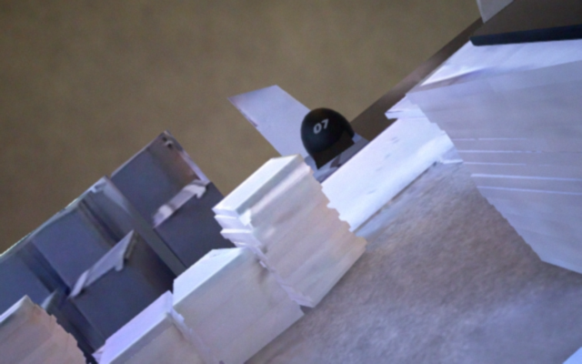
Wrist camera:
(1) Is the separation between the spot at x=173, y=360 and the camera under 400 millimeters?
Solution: no
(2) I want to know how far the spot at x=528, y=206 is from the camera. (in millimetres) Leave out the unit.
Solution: 382
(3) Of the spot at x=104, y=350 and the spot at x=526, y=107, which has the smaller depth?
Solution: spot at x=526, y=107
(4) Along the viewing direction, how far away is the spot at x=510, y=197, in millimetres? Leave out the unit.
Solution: 389
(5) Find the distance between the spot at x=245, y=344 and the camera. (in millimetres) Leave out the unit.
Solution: 641
